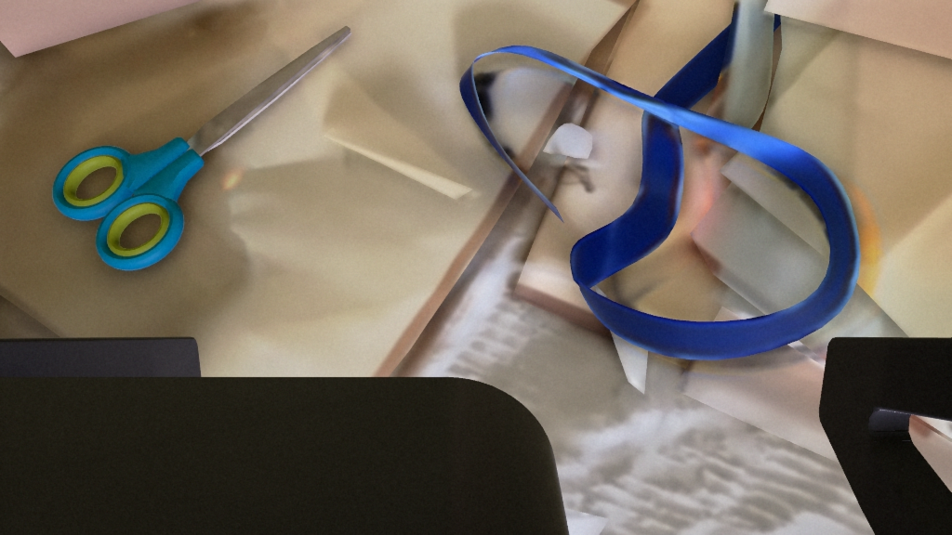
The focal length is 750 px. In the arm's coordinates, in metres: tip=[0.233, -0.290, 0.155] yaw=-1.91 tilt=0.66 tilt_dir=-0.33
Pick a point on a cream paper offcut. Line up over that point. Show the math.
Cream paper offcut: at (461, 189)
Going straight down, the gripper lands at: (493, 488)
Error right in the picture ≈ -0.012 m
Error up in the picture ≈ 0.125 m
Picture right, in the arm's axes = (cos(yaw), sin(yaw)) = (cos(-1.91), sin(-1.91)) = (-0.333, -0.943)
Picture up, in the arm's axes = (-sin(yaw), cos(yaw)) = (0.943, -0.333)
Move = error right × picture right + error up × picture up = -0.012 × (-0.333, -0.943) + 0.125 × (0.943, -0.333) = (0.122, -0.030) m
Target = tip + move = (0.233, -0.290) + (0.122, -0.030) = (0.355, -0.320) m
Length of the move = √(0.122² + (-0.030)²) = 0.126 m
Lined up before the move (within 0.02 m)? 0.126 ≥ 0.02, so no
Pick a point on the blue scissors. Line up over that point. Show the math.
Blue scissors: at (151, 191)
Going straight down, the gripper lands at: (493, 488)
Error right in the picture ≈ -0.149 m
Error up in the picture ≈ 0.124 m
Picture right, in the arm's axes = (cos(yaw), sin(yaw)) = (cos(-1.91), sin(-1.91)) = (-0.333, -0.943)
Picture up, in the arm's axes = (-sin(yaw), cos(yaw)) = (0.943, -0.333)
Move = error right × picture right + error up × picture up = -0.149 × (-0.333, -0.943) + 0.124 × (0.943, -0.333) = (0.167, 0.099) m
Target = tip + move = (0.233, -0.290) + (0.167, 0.099) = (0.400, -0.191) m
Length of the move = √(0.167² + 0.099²) = 0.194 m
Lined up before the move (within 0.02 m)? 0.194 ≥ 0.02, so no
